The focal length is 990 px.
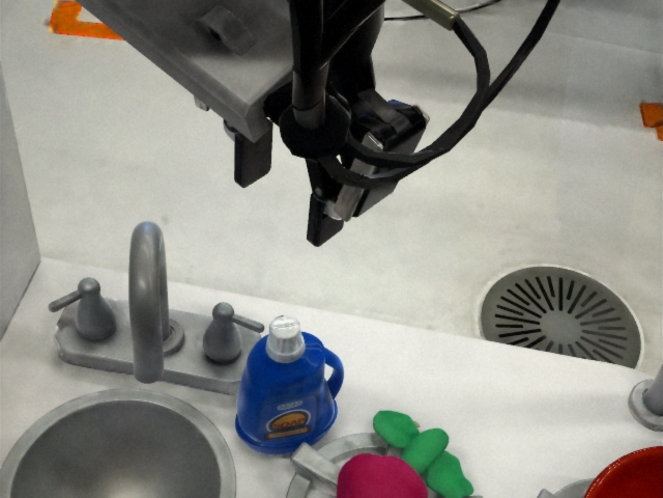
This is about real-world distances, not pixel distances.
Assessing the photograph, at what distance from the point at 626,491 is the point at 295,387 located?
22.9cm

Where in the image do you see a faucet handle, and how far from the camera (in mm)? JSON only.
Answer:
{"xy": [215, 347], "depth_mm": 729}

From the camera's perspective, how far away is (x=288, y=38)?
1.079 ft

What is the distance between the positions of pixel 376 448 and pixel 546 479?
0.413 feet

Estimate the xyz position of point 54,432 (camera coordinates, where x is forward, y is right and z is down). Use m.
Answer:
(0.720, -0.202, 0.133)

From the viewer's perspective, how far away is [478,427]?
742mm

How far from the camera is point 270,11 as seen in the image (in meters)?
0.336

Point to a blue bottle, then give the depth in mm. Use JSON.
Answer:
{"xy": [275, 423], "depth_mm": 676}

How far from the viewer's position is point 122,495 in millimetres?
748

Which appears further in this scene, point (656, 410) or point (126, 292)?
point (126, 292)

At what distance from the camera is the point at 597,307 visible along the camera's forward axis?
1.416 meters

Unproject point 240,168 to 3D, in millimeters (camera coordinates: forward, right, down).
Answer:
(524, -48, -43)

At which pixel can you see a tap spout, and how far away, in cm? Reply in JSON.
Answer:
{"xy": [151, 257], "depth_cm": 61.5}

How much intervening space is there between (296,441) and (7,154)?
292 millimetres

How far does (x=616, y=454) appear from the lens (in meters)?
0.736

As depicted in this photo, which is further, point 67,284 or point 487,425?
point 67,284

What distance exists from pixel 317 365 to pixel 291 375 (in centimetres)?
1.9

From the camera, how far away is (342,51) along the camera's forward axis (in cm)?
41.4

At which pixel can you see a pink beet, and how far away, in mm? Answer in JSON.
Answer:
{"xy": [366, 473], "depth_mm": 644}

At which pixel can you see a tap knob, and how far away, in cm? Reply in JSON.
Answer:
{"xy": [89, 312], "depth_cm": 72.9}

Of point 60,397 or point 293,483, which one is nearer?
point 293,483

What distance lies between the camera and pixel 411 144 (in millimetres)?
439
